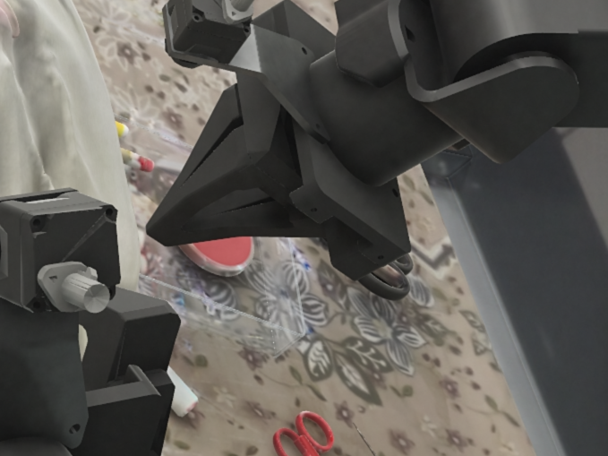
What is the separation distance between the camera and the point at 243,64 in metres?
0.98

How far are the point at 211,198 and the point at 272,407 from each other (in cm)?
10.5

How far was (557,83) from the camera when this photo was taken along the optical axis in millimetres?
970

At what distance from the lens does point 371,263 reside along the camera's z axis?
1.02m

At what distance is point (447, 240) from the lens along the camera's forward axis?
125.2 centimetres

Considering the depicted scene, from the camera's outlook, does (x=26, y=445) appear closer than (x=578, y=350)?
Yes

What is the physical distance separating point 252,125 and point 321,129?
0.03 metres

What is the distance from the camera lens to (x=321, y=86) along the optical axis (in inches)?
39.65

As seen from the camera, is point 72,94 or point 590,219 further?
point 590,219

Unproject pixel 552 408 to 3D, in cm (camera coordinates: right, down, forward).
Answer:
(24.5, 17.9, 252.2)

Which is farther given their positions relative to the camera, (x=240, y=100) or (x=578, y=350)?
(x=578, y=350)

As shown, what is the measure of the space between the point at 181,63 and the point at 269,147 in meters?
0.06

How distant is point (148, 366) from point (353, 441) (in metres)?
0.39

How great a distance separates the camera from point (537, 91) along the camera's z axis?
97.2 cm

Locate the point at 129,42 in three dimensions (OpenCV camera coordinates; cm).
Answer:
(-8.0, -8.5, 116.4)

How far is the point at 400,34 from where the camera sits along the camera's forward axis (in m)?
0.99

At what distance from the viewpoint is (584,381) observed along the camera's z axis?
2498 mm

